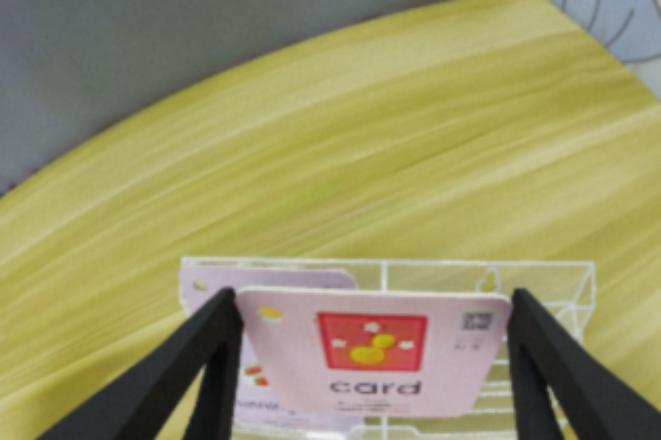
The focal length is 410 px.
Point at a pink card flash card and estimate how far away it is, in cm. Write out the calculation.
Location: (327, 356)
Opposite edges: (252, 349), (494, 356)
Apparent size = sqrt((494 - 252)^2 + (356 - 349)^2) = 242 px
True size ≈ 7.9 cm
Depth = focal length * true size / apparent size = 410 * 7.9 / 242 = 13.4 cm
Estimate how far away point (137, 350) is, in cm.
25.3
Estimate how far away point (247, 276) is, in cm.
16.1
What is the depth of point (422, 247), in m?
0.284
